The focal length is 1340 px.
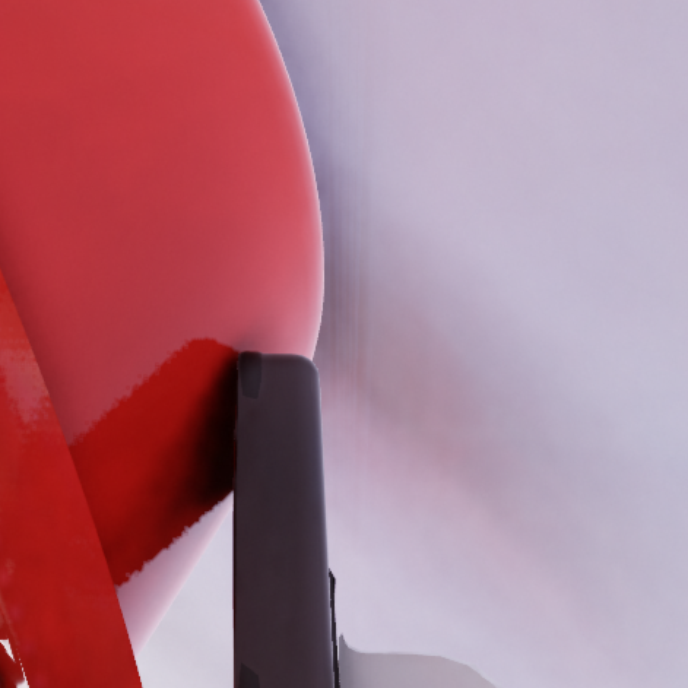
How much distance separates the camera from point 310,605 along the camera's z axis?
94mm

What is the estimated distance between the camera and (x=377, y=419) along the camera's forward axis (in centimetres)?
15.0

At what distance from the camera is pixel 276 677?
0.09m

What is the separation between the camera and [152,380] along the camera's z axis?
10.1cm

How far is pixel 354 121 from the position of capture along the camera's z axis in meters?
0.13

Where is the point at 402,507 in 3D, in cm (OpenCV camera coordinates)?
(0.6, 1.8, 15.5)

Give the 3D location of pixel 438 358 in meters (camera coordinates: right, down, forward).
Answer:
(0.009, 0.001, 0.135)

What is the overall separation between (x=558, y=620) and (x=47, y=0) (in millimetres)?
82

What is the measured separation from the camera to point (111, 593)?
7.5 centimetres

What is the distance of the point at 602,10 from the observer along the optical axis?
0.10 m

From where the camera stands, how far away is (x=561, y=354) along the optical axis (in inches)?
4.72

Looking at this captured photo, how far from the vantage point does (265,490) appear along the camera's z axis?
3.95 inches

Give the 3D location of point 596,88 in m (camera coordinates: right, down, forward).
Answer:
(0.019, -0.019, 0.102)

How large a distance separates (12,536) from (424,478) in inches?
3.15
